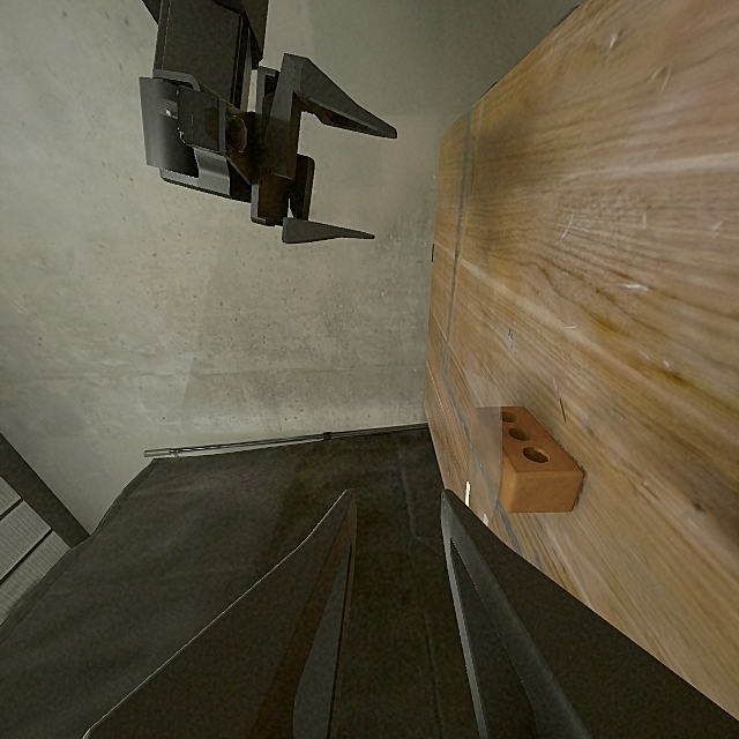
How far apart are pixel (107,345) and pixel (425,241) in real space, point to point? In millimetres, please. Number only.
998

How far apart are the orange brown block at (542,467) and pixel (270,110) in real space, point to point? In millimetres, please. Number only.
336

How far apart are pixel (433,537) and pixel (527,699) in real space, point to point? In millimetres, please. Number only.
649

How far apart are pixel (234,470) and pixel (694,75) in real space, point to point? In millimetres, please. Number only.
1016

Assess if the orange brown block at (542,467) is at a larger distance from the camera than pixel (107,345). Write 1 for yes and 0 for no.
0

